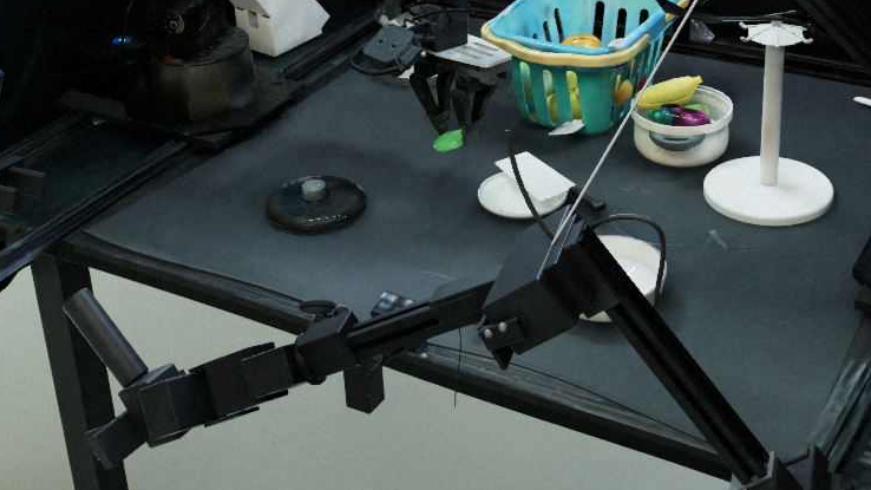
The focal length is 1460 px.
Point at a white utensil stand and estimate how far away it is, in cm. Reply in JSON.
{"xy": [737, 189], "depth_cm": 159.4}
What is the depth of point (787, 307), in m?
1.41
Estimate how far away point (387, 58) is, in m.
1.54
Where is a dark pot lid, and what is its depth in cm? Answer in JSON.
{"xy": [334, 200], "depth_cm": 161.5}
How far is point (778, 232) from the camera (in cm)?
153.9
